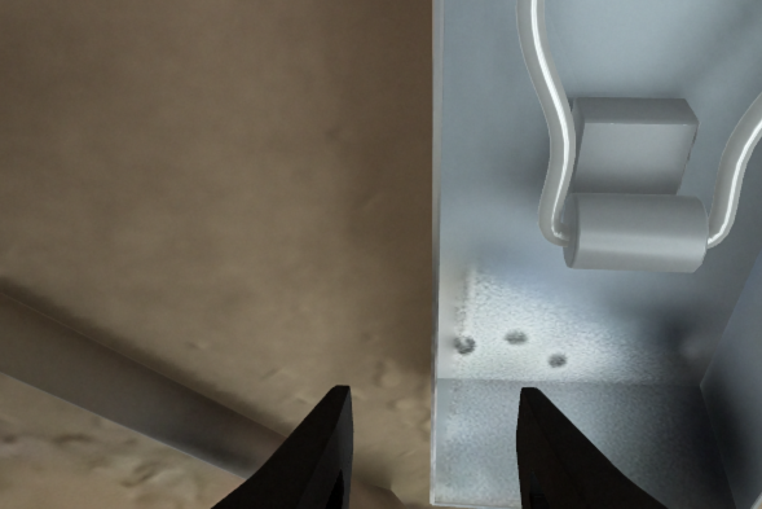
Sideways distance, fingertips to the spot at (580,257)? Roughly is fine. Reply in plain English.
Answer:
Something like 3cm to the right.
Sideways distance, fingertips to the spot at (607,324)? Roughly is fine. Reply in plain English.
Answer:
Something like 6cm to the right.
Can you tell me how I should move the hand, sideways, vertically and forward or back, to get to the spot at (533,95)? Roughly is fine. Reply in plain English.
Answer:
3cm to the right, 4cm up and 7cm forward in the gripper frame.
How far ahead of the fingertips is the spot at (607,324), measured along the gripper's pointing direction? Roughly is fine. Reply in plain English.
Answer:
Approximately 8cm.
